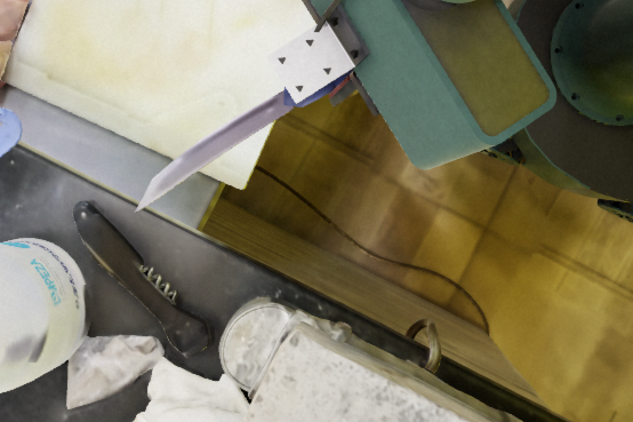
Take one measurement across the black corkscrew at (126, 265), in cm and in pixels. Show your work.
Actual span ≈ 13.2 cm
Opposite edges: (73, 208), (203, 348)
Span in the image = √((203 - 73)² + (348 - 208)²) = 191 px
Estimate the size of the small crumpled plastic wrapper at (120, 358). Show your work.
Actual span ≈ 6.7 cm
Opposite edges: (68, 376), (161, 345)
Span in the image = √((161 - 68)² + (376 - 345)²) = 98 px
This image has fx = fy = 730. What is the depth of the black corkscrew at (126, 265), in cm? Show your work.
Depth = focal length × actual span / span in the image = 730 × 13.2 / 191 = 50.5 cm
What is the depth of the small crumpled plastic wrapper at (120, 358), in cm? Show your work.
Depth = focal length × actual span / span in the image = 730 × 6.7 / 98 = 49.9 cm
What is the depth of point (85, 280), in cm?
50.7
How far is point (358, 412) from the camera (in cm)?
43.2
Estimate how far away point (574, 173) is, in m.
1.286
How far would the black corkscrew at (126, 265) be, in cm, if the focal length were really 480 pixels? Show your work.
Depth = focal length × actual span / span in the image = 480 × 13.2 / 191 = 33.2 cm
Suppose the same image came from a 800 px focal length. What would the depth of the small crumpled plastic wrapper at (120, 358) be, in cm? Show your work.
Depth = focal length × actual span / span in the image = 800 × 6.7 / 98 = 54.7 cm
